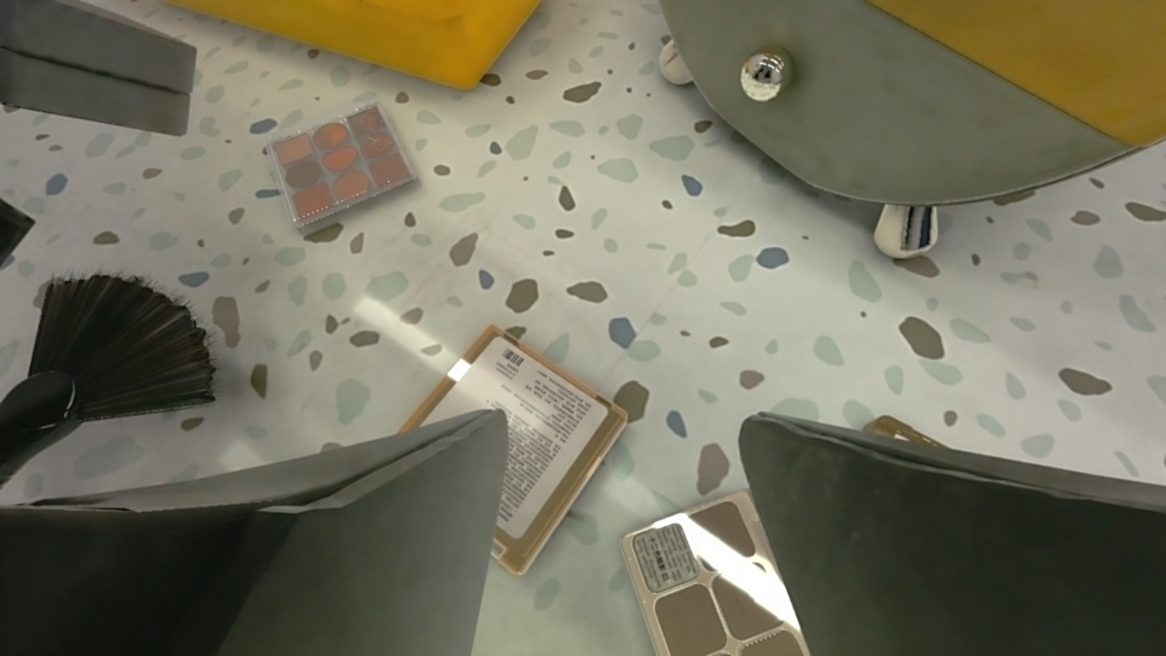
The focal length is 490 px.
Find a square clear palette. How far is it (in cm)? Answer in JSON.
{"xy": [333, 162], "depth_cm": 25.6}
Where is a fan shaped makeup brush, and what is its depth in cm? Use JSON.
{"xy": [92, 324], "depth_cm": 17.8}
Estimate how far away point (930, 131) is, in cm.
17.1
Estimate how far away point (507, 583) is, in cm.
17.9
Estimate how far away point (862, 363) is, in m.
0.209
